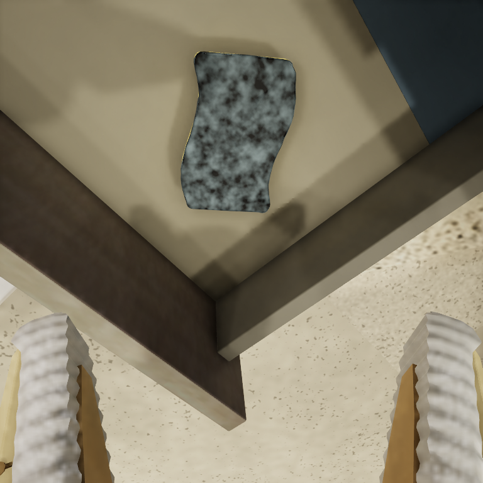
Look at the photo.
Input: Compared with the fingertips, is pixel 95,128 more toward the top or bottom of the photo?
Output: top
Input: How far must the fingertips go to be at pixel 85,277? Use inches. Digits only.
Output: 5.3
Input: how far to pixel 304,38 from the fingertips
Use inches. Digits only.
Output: 8.3
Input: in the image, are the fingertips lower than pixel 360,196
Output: yes
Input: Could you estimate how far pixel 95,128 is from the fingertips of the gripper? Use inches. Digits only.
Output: 8.2
